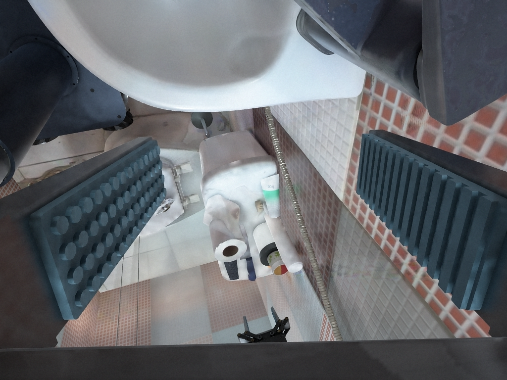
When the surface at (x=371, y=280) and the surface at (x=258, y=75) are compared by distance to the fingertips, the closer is the surface at (x=258, y=75).
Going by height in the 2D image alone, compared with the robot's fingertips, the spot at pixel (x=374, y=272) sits lower.
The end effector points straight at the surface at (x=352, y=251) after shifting 0.17 m right and 0.25 m down.
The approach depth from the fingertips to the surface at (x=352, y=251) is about 0.32 m.
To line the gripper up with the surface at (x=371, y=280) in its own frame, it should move 0.18 m right and 0.27 m down.
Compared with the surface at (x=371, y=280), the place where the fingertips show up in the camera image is higher.
